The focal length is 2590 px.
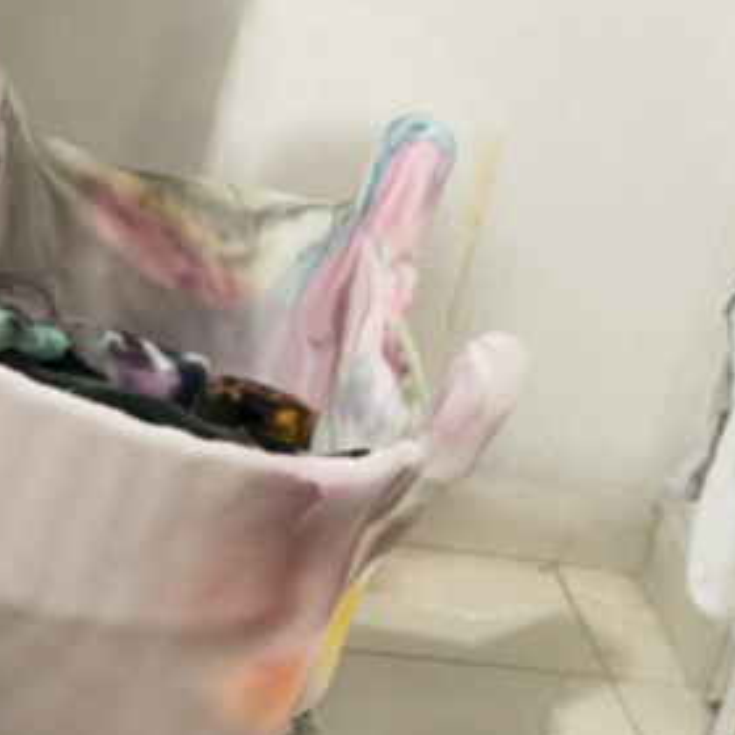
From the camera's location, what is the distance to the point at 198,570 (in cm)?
196.5

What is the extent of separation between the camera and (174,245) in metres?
2.575

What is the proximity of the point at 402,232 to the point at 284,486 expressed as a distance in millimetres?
634

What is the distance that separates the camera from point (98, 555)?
1952mm

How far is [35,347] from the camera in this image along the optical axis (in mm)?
2215

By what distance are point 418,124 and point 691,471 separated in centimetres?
43.4

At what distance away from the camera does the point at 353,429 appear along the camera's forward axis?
250.7 cm

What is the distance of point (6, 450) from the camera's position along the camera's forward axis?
1.919 meters

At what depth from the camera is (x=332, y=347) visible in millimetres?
2560

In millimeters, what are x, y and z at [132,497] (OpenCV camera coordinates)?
(-173, 95, 1926)

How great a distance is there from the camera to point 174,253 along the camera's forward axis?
2575 mm

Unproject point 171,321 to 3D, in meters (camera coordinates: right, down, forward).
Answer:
(-0.194, -0.046, 2.574)

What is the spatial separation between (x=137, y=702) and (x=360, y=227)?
2.151 ft

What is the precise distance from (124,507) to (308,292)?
26.11 inches
